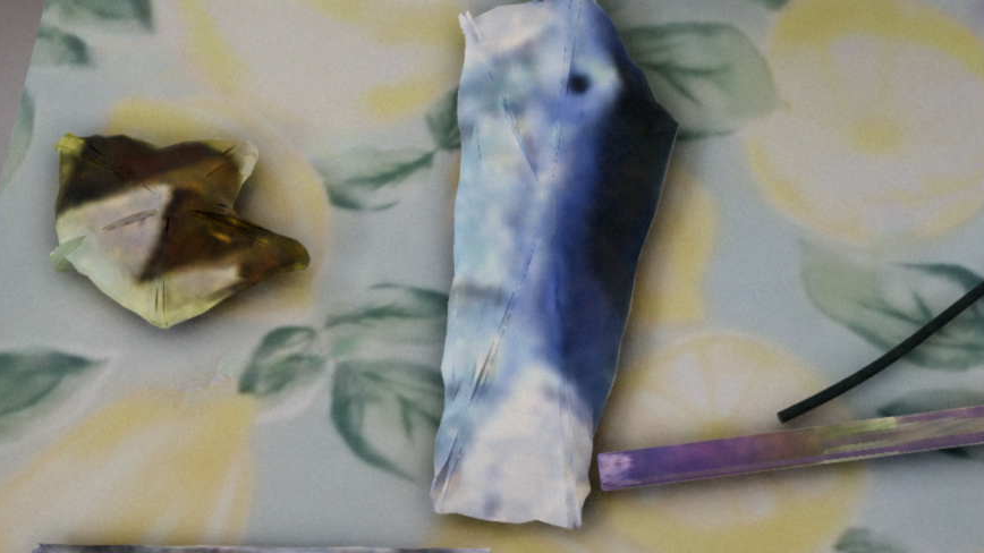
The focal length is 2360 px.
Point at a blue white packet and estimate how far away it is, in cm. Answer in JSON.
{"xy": [541, 227], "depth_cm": 62.1}
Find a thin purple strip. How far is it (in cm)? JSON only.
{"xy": [709, 466], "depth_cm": 59.0}
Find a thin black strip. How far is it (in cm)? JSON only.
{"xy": [882, 360], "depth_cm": 60.5}
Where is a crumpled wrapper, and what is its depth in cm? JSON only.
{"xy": [181, 210], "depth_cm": 63.5}
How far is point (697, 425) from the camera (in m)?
0.60
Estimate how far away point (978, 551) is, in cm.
58.1
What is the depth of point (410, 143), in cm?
65.6
